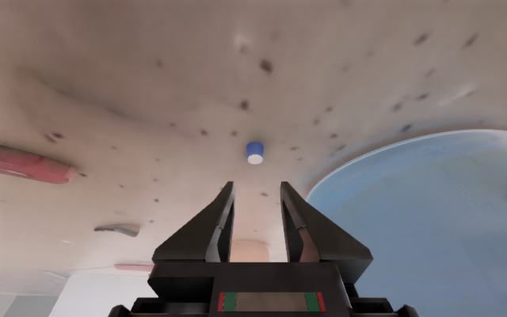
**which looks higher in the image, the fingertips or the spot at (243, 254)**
the fingertips

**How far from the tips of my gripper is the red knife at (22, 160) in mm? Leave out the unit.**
243

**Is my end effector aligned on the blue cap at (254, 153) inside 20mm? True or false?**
true

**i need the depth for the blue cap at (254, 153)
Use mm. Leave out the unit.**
174

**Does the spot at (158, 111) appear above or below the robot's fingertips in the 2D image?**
above

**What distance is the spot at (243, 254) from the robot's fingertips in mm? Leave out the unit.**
355

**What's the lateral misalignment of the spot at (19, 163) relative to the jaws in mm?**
241 to the left

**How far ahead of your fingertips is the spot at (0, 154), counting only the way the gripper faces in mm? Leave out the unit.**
41

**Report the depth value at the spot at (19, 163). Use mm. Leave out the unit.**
183

